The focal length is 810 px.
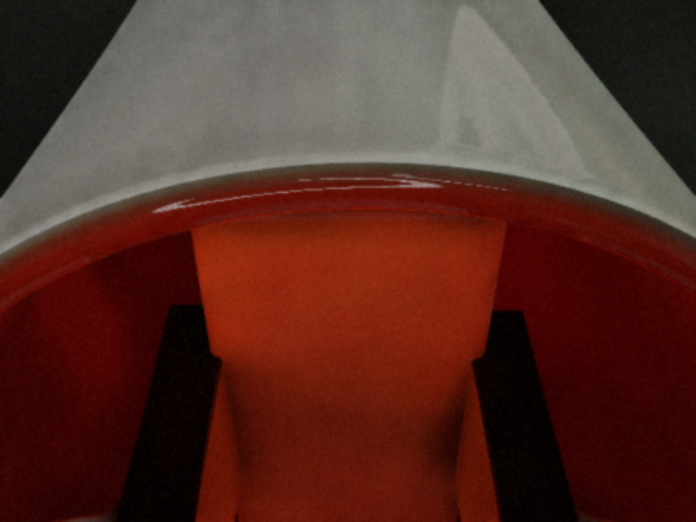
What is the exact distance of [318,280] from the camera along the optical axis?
0.256ft

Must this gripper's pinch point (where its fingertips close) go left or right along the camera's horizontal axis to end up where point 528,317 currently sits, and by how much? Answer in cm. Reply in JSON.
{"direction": "right", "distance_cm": 2.9}

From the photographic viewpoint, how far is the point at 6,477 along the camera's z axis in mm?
93

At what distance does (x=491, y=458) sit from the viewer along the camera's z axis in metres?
0.076

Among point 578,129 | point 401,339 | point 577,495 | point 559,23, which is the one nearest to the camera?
point 578,129

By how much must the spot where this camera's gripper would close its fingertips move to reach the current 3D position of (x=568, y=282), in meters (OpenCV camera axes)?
(0.034, -0.009, 0.025)

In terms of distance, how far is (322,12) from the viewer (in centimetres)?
7.5

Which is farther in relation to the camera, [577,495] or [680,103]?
[680,103]

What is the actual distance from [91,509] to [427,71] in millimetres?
75

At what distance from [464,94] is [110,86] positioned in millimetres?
35

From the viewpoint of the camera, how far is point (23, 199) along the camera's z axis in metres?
0.062

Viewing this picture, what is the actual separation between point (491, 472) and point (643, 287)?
38mm

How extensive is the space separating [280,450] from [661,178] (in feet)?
0.179

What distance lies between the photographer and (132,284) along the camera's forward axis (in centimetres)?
12.8

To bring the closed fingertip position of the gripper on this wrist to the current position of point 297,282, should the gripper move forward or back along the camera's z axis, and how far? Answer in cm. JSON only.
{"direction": "back", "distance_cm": 2.1}

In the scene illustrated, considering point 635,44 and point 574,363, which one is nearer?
point 574,363

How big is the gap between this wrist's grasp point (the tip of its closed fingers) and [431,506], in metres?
0.023

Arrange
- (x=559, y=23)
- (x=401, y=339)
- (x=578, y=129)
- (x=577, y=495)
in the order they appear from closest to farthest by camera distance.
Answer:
(x=578, y=129) → (x=401, y=339) → (x=577, y=495) → (x=559, y=23)

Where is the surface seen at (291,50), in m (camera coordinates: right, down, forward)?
(-0.005, -0.018, 0.067)

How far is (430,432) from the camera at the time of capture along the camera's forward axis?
0.094 meters

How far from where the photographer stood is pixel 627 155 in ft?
0.208

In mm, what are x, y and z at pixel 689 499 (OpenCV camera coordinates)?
(40, 28, 93)

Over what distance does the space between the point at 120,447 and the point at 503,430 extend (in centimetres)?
6.0

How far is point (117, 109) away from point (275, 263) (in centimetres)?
2.0

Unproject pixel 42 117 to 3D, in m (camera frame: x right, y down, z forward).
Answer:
(-0.066, -0.031, 0.173)

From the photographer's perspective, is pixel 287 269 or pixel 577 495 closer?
pixel 287 269

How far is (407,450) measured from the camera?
96 mm
